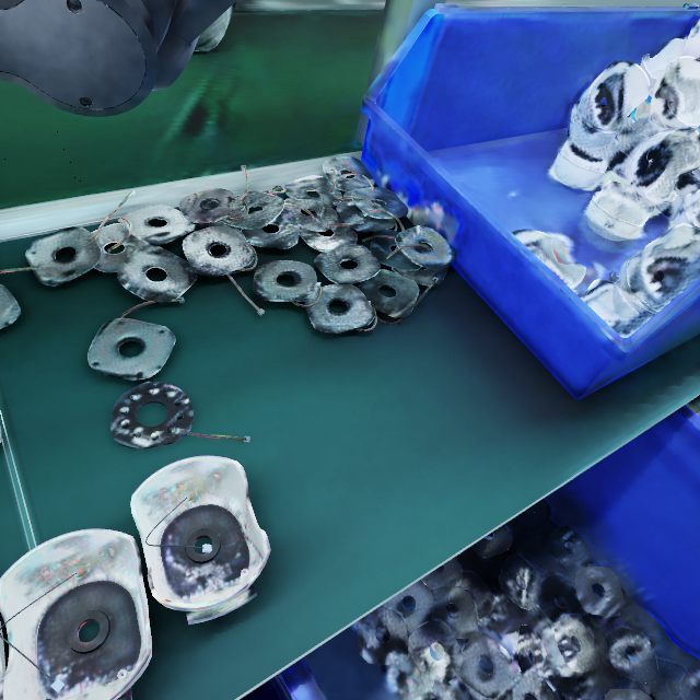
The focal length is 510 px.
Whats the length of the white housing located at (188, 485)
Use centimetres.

9.2

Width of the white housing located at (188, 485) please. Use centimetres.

6.5

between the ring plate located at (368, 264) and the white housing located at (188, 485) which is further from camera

ring plate

